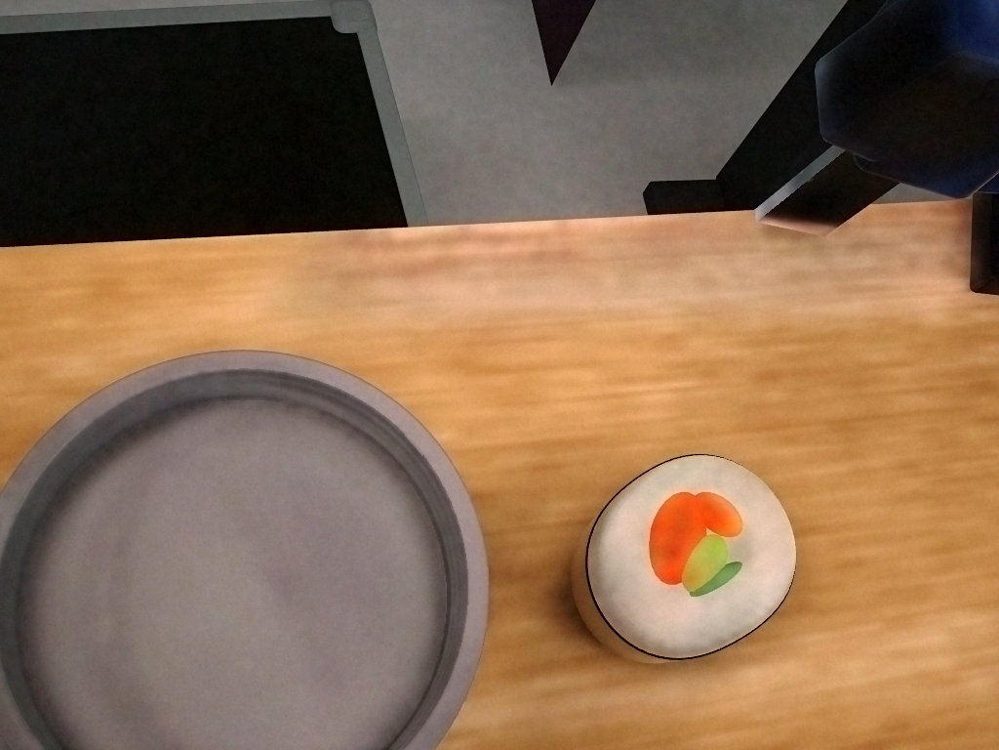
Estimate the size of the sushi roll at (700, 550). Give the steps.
Actual size ≈ 4.2 cm
Opposite edges: (587, 626), (777, 499)
Size in pixels = √((777 - 587)² + (626 - 499)²) = 229 px
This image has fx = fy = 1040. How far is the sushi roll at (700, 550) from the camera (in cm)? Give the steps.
Depth = focal length × actual size / size in pixels = 1040 × 4.2 / 229 = 19.1 cm
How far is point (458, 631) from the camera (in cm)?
14.2
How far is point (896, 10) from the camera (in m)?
0.196
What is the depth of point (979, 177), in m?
0.213
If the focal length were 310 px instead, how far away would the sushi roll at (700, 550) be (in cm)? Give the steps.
Depth = focal length × actual size / size in pixels = 310 × 4.2 / 229 = 5.7 cm
